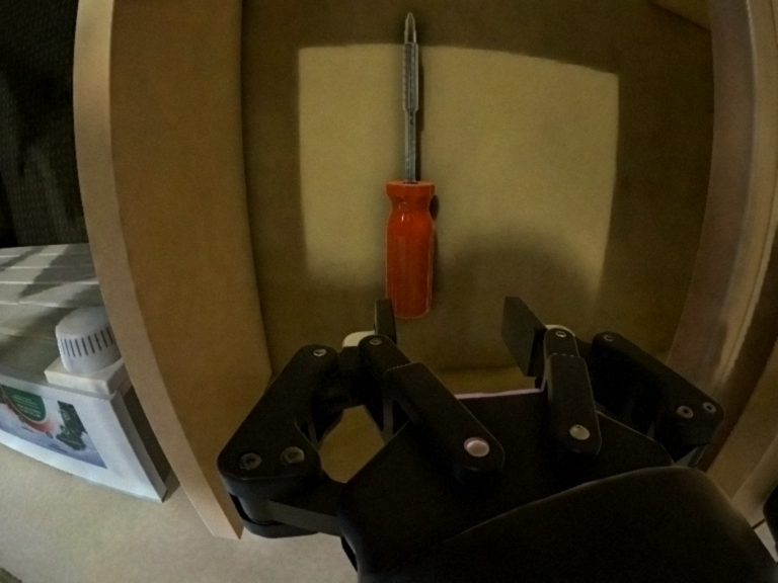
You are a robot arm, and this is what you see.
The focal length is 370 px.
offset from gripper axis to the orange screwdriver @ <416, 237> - 9 mm left / 23 mm up
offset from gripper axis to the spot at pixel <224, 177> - 120 mm left / 63 mm up
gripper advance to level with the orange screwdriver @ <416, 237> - 55 mm
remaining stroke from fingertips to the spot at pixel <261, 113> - 82 mm
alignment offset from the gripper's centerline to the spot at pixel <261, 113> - 106 mm left / 101 mm up
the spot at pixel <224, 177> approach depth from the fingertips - 48 mm
